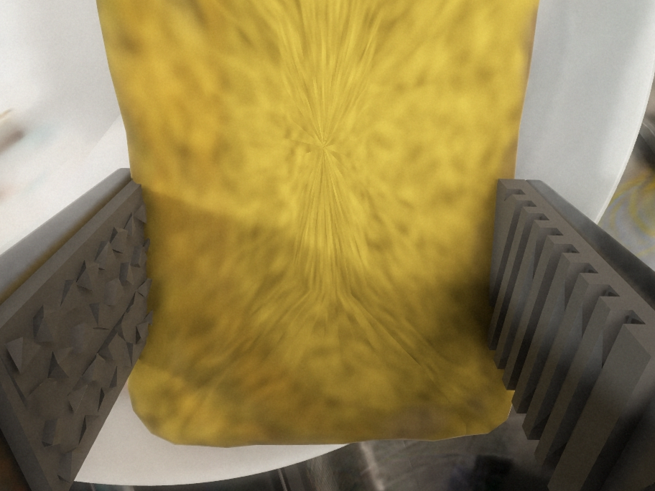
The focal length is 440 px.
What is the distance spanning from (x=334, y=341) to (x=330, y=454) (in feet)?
0.898

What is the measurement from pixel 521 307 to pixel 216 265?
44 millimetres

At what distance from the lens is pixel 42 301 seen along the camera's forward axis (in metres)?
0.043

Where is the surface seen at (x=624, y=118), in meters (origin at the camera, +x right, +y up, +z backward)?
(0.073, 0.031, -0.108)

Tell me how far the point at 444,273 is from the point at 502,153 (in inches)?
0.79

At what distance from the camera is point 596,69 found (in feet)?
0.362

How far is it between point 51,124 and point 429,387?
0.423 feet

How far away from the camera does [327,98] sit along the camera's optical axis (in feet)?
0.211

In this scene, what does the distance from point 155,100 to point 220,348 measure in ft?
0.124

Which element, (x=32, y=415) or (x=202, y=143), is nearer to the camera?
(x=32, y=415)

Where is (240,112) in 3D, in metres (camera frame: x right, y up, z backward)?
(-0.013, 0.019, -0.064)

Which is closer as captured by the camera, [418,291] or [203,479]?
[418,291]

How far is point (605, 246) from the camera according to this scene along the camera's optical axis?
0.166ft

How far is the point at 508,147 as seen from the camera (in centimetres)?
6.8

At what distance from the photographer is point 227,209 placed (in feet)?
0.218

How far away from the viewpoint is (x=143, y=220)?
0.064 m

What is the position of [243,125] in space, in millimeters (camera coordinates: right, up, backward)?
(-12, 17, -64)

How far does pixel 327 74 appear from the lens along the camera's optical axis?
0.207 ft

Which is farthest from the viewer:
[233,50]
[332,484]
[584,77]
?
[332,484]

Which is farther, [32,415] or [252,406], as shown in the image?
[252,406]

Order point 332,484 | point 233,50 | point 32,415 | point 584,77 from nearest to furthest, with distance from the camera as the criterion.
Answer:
1. point 32,415
2. point 233,50
3. point 584,77
4. point 332,484

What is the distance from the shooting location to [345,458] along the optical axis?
321mm
